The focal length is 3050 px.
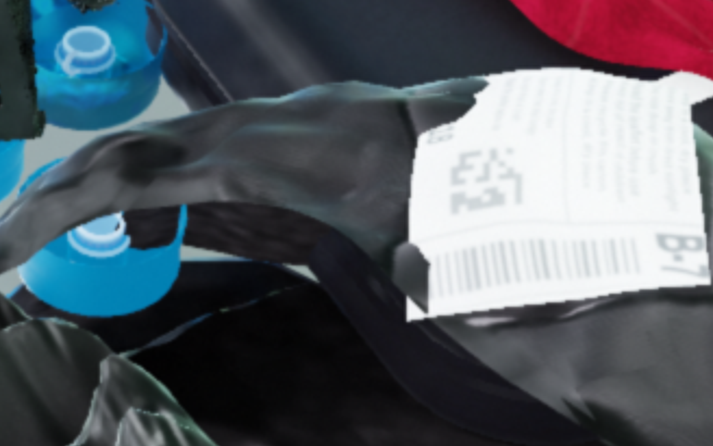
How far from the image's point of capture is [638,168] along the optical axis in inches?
34.14

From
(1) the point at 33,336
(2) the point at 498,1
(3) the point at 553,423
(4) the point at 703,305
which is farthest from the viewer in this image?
(2) the point at 498,1

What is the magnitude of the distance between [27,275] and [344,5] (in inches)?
5.48

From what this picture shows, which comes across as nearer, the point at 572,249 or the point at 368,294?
the point at 572,249

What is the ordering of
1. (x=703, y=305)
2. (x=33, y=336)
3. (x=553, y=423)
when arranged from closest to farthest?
(x=703, y=305) < (x=33, y=336) < (x=553, y=423)

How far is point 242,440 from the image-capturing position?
967 millimetres

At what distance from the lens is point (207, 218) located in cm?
101.4

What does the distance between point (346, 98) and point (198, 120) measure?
48 mm

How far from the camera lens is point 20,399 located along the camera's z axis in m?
0.90

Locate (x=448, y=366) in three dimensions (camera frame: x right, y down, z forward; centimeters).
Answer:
(2.9, 4.5, 96.3)

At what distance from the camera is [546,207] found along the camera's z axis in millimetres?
861

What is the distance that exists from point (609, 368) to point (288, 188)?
0.12 meters

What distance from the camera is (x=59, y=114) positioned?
1065mm

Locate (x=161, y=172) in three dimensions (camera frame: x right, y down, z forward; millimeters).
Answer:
(-59, -15, 917)

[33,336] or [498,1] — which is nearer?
[33,336]

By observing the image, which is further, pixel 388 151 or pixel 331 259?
pixel 331 259

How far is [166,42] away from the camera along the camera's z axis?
107.5 cm

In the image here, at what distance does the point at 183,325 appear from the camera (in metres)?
1.00

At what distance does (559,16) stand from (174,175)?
16.1 cm

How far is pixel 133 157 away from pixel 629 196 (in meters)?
0.16

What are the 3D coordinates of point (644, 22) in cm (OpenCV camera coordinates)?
(9.4, -6.5, 99.5)

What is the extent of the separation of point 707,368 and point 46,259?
25.6 centimetres

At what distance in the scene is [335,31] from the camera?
1011mm
